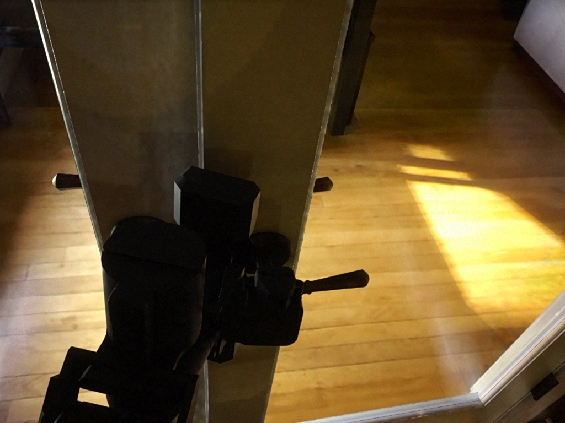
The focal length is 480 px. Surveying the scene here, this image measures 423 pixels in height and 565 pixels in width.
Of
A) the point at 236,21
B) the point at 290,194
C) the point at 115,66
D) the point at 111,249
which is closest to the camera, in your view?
the point at 111,249

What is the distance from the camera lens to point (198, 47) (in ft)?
1.358

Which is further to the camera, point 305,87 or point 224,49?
point 305,87

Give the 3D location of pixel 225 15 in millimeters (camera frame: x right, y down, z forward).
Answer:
(-38, -133, 328)

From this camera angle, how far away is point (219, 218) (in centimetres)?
35.4

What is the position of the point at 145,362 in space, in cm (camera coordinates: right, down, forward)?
(-7.5, 8.3, 26.5)

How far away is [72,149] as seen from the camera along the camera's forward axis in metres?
0.441

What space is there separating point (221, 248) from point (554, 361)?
0.918 meters

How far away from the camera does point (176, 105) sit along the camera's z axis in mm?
413

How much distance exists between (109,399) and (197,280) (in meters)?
0.114

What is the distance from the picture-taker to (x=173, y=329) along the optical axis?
0.889ft

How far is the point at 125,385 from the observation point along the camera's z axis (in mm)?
265

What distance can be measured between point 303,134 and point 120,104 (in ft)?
0.512

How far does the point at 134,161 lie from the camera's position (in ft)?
1.482

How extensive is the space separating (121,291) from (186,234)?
0.056 meters

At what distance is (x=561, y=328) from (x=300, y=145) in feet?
2.407

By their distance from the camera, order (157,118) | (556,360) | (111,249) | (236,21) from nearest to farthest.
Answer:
1. (111,249)
2. (236,21)
3. (157,118)
4. (556,360)

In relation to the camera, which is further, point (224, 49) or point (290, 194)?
point (290, 194)

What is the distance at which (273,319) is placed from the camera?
36.9 centimetres

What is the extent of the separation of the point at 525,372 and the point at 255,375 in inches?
24.45

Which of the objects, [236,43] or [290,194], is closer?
[236,43]

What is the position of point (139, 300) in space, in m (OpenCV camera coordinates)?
(-0.071, 0.044, 0.241)

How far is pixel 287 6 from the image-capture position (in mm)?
331
